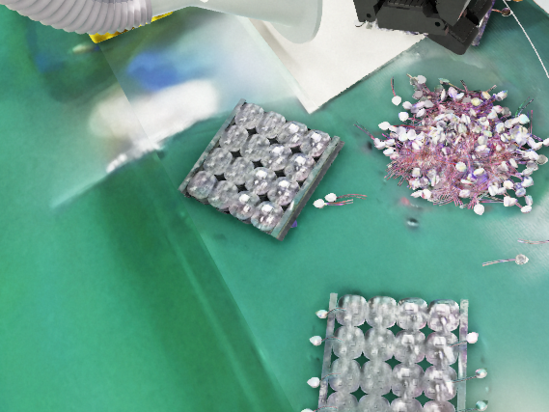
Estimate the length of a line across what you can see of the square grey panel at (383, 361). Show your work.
True span ≈ 12.0 cm
Opposite edges: (323, 355), (486, 372)
Span in pixels = √((486 - 323)² + (372 - 355)²) = 164 px
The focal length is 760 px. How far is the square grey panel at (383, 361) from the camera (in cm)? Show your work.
Depth = focal length × true span / span in pixels = 760 × 12.0 / 164 = 55.6 cm
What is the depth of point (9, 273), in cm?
71.7
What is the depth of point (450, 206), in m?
0.62
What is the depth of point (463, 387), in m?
0.55
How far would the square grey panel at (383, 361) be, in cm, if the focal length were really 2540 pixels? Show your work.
Depth = focal length × true span / span in pixels = 2540 × 12.0 / 164 = 185.9 cm
